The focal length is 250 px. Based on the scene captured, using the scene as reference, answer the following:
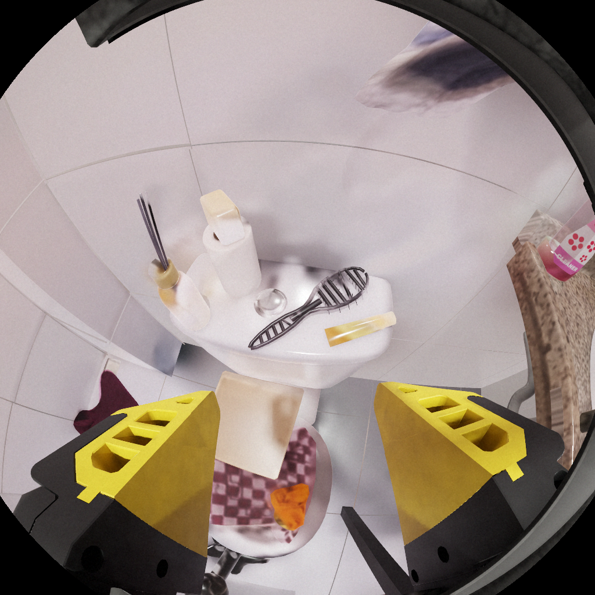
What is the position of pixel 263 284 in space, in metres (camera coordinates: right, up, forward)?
(-0.056, 0.021, 0.401)

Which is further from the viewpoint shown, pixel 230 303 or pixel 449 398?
pixel 230 303

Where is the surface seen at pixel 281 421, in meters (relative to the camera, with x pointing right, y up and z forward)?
(-0.041, -0.316, 0.574)

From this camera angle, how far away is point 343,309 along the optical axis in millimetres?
377

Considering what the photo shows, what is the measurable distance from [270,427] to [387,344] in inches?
15.56

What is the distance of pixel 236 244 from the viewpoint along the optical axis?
0.296m

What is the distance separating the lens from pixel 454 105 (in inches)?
5.61

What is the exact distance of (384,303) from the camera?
0.381m

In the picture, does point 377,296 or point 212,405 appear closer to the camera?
point 212,405

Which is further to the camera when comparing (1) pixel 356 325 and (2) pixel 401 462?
(1) pixel 356 325

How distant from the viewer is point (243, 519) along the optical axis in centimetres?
44.0

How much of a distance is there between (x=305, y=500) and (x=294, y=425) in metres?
0.208

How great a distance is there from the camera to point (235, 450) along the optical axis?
0.530 m

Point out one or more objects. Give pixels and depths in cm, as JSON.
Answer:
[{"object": "black hairbrush", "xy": [304, 311], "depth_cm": 35.5}, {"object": "soap bar", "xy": [227, 232], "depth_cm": 27.7}, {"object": "flat beige square slab", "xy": [258, 416], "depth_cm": 57.9}, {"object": "reed diffuser bottle", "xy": [174, 282], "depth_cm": 27.2}, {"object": "small yellow tube", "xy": [357, 329], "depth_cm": 34.2}]

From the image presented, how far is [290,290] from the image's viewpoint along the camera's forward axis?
39.5 cm

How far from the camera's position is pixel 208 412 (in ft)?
0.255

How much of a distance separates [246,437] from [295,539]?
0.322m

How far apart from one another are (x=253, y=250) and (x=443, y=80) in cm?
30.2
